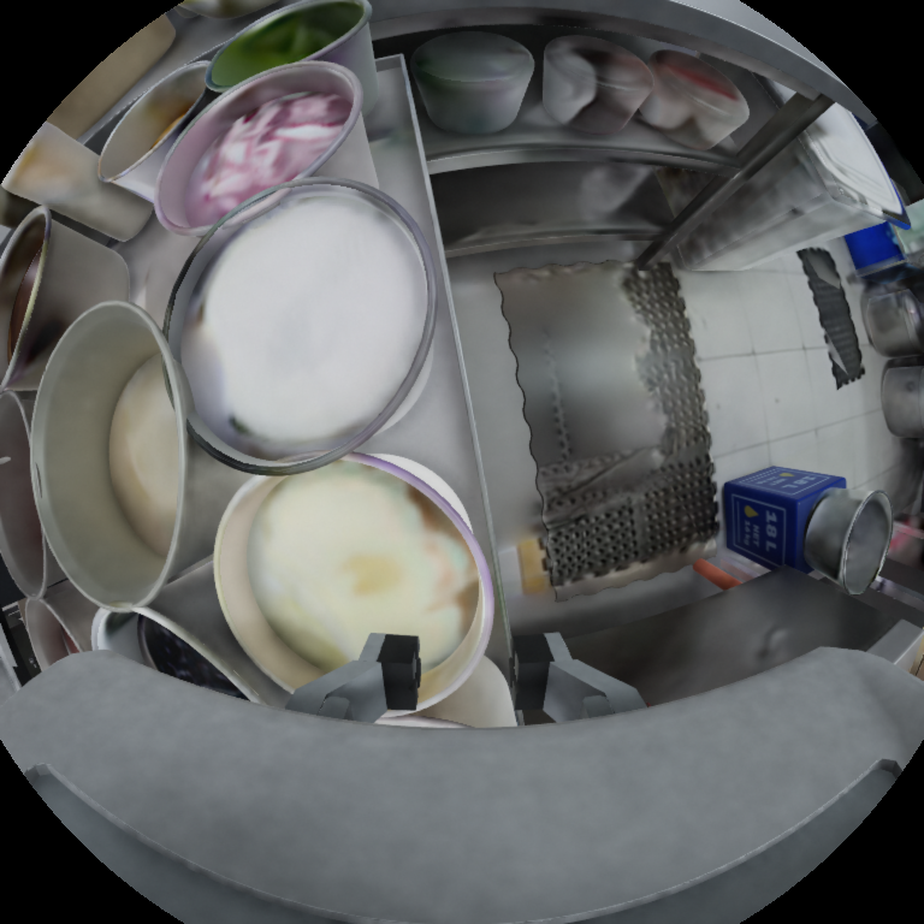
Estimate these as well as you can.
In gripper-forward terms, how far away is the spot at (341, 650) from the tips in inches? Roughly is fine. about 2 inches
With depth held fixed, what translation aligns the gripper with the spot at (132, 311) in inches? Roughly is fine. 6 inches left, 5 inches up
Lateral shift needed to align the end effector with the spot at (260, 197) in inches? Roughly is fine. 3 inches left
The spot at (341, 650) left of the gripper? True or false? true
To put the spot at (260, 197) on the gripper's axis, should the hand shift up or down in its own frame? up
